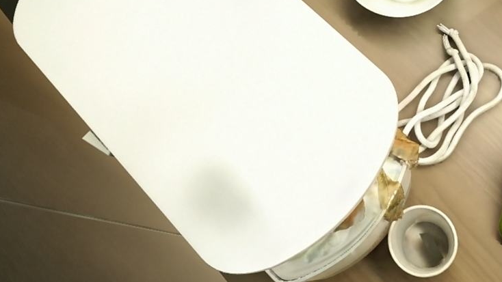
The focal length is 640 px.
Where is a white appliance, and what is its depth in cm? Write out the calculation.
Position in the image: (217, 66)
Edge pixels: (133, 178), (307, 5)
Size in pixels = sqrt((307 - 133)^2 + (178 - 5)^2) = 245 px
Actual size: about 14.4 cm
Depth = focal length * actual size / size in pixels = 640 * 14.4 / 245 = 37.6 cm
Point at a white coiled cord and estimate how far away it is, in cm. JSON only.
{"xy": [437, 110], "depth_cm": 64.9}
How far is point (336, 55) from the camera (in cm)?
37.7
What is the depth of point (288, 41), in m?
0.384
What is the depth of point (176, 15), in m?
0.400
